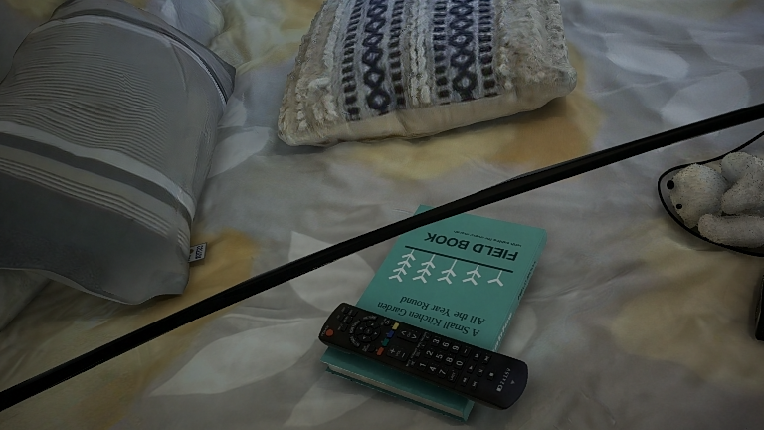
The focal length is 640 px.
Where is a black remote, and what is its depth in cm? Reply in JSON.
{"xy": [442, 353], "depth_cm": 60.0}
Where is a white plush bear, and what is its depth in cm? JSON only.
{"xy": [687, 195], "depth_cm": 70.2}
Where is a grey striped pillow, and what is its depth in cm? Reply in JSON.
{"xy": [102, 208], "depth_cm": 82.2}
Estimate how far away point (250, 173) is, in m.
1.006
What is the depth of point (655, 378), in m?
0.589
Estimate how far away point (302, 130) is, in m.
1.011
